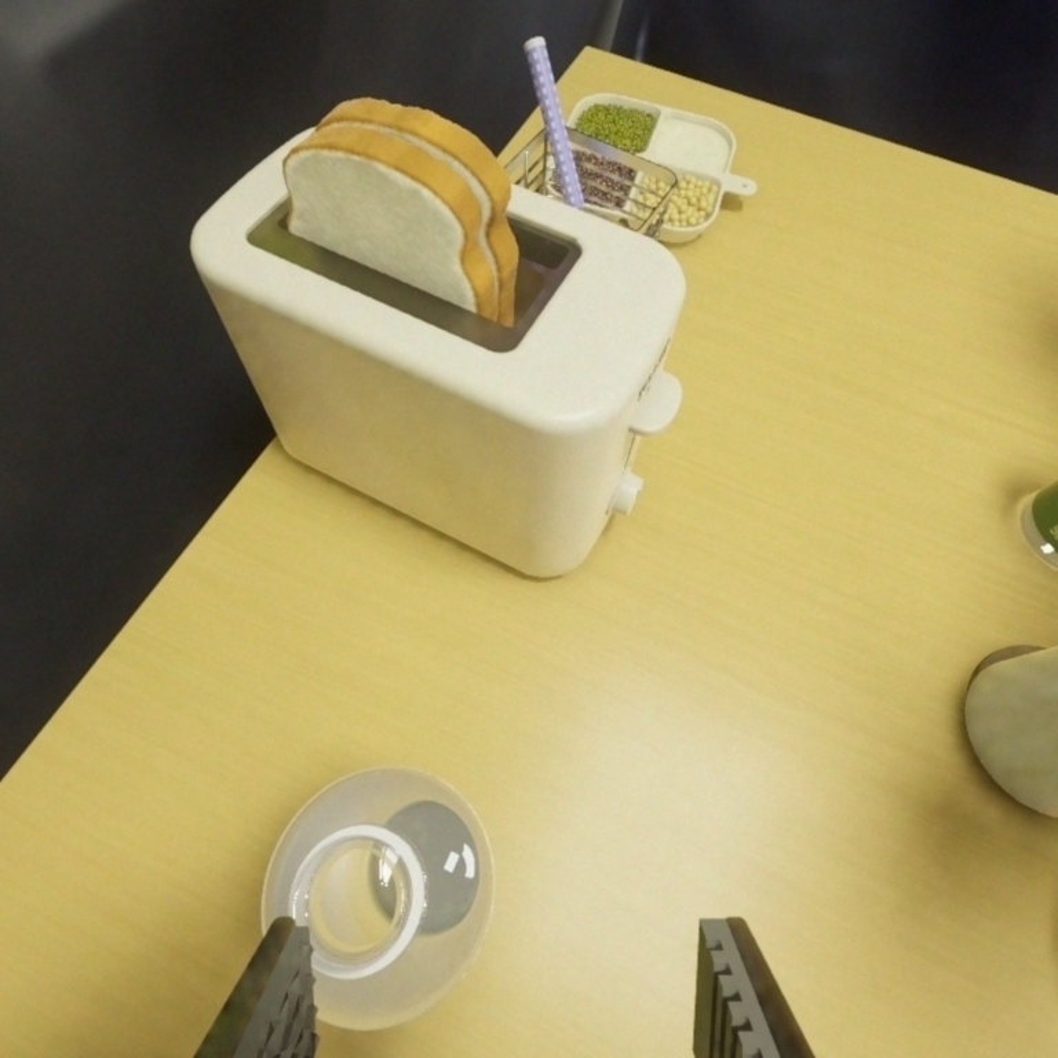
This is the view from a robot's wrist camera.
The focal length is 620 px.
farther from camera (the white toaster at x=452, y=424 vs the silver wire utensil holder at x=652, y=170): The silver wire utensil holder
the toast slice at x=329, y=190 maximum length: 8.9 centimeters
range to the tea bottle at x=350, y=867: 26.0 centimeters
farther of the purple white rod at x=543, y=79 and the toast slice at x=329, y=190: The purple white rod
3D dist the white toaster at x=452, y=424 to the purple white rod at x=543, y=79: 29.5 centimeters
